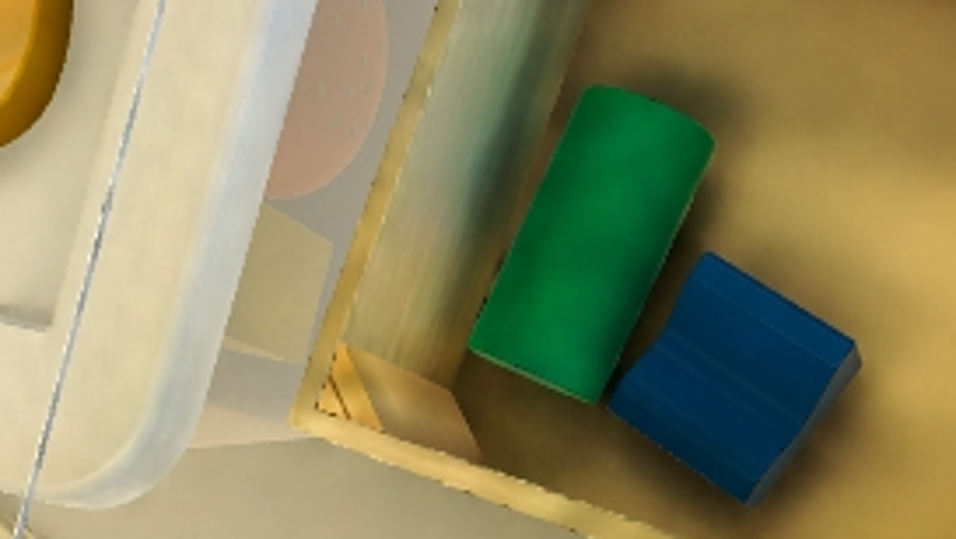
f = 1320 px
**Question:** Looking at the small blue block near <733, 355>, how wide is it (metres)? Tell me briefly.
**Answer:** Roughly 0.034 metres.

**Question:** If you measured straight from the small blue block near <733, 355> to the green cylinder block near <621, 190> with a ruler, what would you get (metres)? Tell me briefly.
**Answer:** 0.038 metres or so.

**Question:** Let's figure out how wide the green cylinder block near <621, 190> is. I need it in metres. Tell me briefly.
**Answer:** I'd estimate 0.028 metres.

